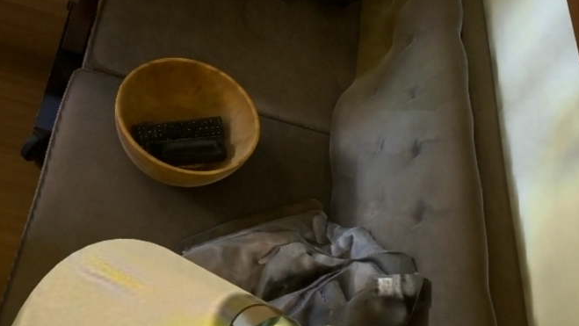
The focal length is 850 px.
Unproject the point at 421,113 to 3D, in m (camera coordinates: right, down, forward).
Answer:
(0.265, -0.099, 1.701)

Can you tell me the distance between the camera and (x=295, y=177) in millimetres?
1817

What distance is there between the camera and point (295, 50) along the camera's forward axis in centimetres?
202.0

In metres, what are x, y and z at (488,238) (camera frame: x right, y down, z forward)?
(0.363, 0.138, 1.542)

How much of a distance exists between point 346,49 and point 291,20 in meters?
0.16

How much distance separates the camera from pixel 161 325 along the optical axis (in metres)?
0.70

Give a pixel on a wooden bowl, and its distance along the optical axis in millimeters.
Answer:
(171, 97), 1740 millimeters

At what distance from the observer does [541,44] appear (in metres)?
1.67

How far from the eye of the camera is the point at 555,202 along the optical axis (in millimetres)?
1486

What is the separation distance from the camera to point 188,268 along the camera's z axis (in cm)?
79.7

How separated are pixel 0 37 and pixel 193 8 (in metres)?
0.66

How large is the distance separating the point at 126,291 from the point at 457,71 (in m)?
1.14

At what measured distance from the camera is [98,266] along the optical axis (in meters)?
0.78

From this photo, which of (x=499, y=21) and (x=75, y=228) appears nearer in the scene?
(x=75, y=228)

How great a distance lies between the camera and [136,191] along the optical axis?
1626 millimetres

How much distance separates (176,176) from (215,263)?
17.3 centimetres

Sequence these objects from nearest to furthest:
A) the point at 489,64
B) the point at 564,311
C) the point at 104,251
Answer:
the point at 104,251, the point at 564,311, the point at 489,64

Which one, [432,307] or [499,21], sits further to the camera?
[499,21]
